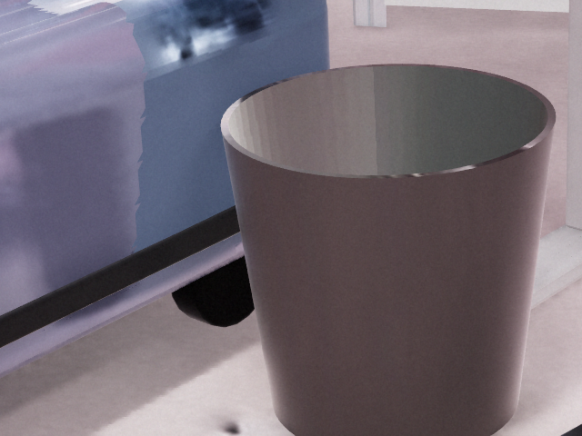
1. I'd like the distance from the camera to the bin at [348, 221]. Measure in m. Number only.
1.47
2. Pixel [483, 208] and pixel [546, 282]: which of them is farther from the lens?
pixel [546, 282]
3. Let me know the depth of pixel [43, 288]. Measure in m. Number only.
1.54
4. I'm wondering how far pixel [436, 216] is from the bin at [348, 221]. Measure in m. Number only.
0.07
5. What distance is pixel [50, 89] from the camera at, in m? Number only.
1.50
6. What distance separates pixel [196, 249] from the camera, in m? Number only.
1.68
